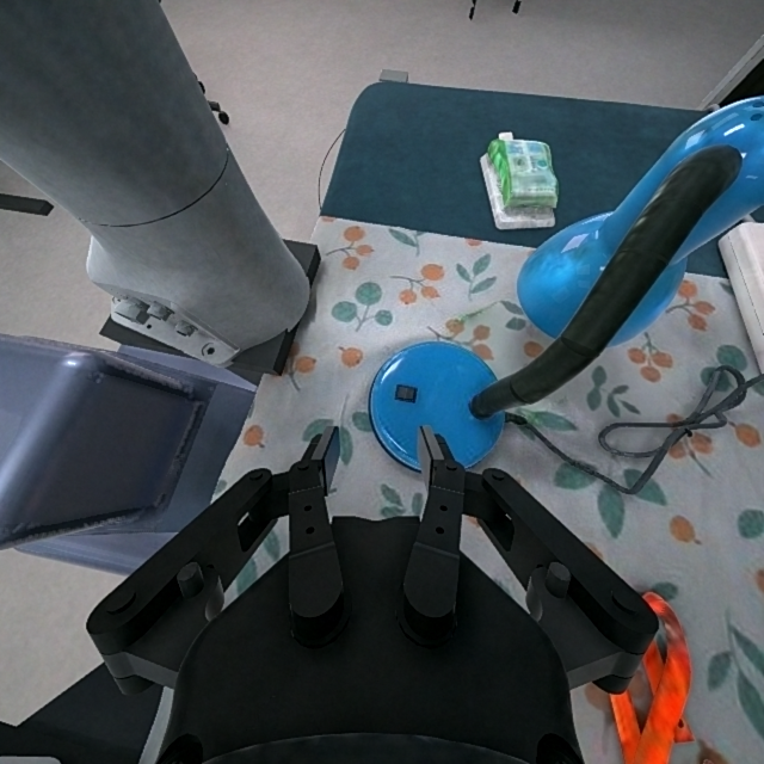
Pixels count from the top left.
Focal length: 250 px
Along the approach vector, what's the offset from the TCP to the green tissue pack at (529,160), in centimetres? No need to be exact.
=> ~29 cm
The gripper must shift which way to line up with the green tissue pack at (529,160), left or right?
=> right
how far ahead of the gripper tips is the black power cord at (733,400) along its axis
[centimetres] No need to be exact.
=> ~10 cm
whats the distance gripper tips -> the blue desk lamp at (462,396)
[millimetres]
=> ~132 mm
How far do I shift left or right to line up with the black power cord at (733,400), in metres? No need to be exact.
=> right 0.36 m
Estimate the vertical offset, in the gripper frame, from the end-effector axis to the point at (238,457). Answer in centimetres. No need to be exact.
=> down 7 cm
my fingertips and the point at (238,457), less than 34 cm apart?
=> yes
